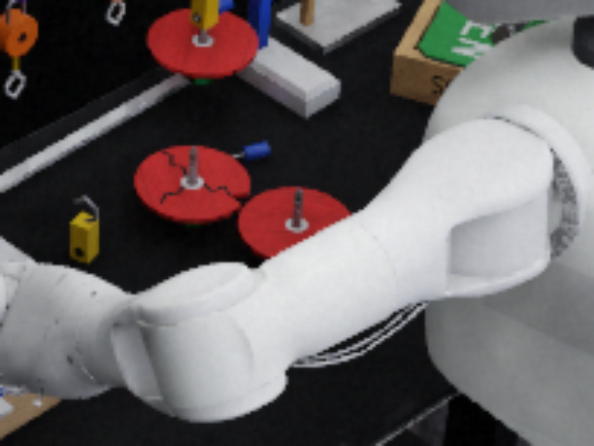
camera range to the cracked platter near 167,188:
3.30 meters
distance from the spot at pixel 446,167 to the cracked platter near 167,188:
0.70 meters
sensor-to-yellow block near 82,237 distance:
3.25 meters
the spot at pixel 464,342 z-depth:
2.94 meters
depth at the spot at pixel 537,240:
2.68 meters
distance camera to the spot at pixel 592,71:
2.77 meters
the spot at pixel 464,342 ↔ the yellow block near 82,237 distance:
0.51 meters
